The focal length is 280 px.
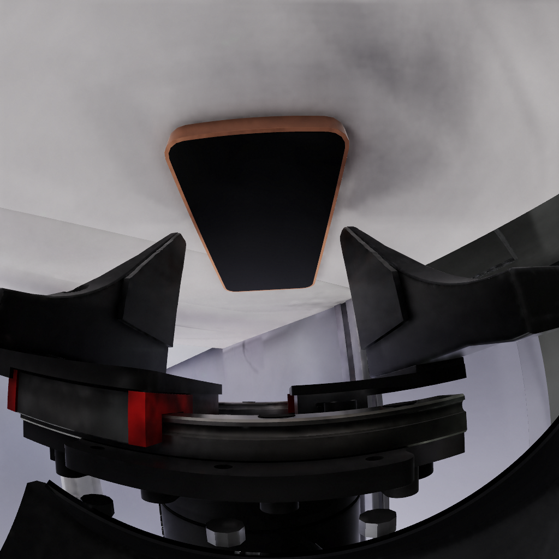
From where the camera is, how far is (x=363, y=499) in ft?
0.742

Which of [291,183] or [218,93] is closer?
[218,93]

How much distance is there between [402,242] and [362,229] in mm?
41

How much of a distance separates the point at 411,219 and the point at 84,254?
9.36 inches

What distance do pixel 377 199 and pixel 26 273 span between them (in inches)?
12.12

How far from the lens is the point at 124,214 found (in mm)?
145

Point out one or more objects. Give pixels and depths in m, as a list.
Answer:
- flat rounded slab (226,179): 0.117 m

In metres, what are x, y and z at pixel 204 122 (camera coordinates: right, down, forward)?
(-0.030, -0.062, 0.097)

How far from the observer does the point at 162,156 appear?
0.111 metres

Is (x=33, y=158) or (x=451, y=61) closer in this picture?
(x=451, y=61)

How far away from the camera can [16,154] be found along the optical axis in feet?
0.281

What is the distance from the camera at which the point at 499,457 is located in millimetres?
644

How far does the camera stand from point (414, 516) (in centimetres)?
81.8

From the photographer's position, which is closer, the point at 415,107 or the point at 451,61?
the point at 451,61

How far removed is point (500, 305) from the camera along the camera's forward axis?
4.1 cm

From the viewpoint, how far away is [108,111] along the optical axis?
0.083 meters

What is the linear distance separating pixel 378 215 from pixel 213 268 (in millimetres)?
129

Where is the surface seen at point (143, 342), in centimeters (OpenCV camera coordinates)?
(-5.6, 2.6, 10.4)
